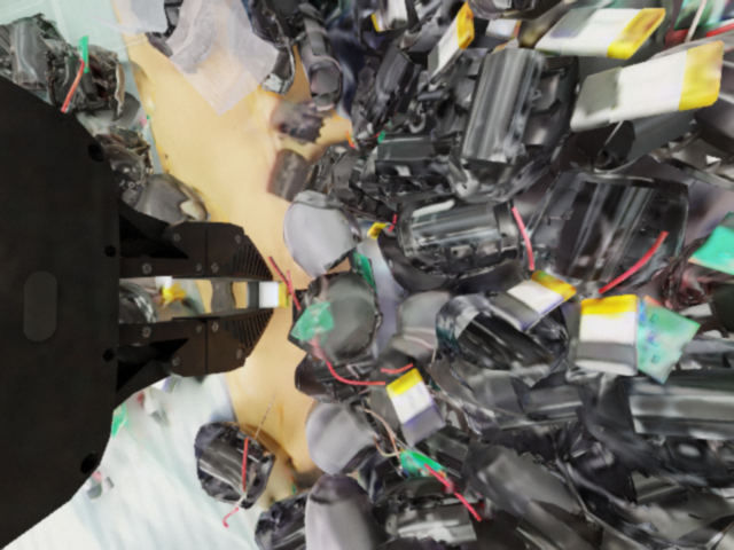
1. Find the distance between the spot at (1, 71) and the camera. Answer in millimetres. Leave out the unit.
201
2. Which one is deeper in the image, the spot at (145, 264) or the spot at (52, 203)?
spot at (145, 264)
3. Check which of the spot at (555, 142) and the spot at (129, 151) is farther from the camera.
spot at (129, 151)
4. What's the range from the camera to the spot at (345, 476) (millimetres)? Leave out the unit.
183
5. How much distance separates the camera from the spot at (621, 209) (millimetres)? Leave out the unit.
103
6. In the actual world, the spot at (129, 151) is how far from the spot at (52, 203) (millimetres)? Leave out the unit.
187
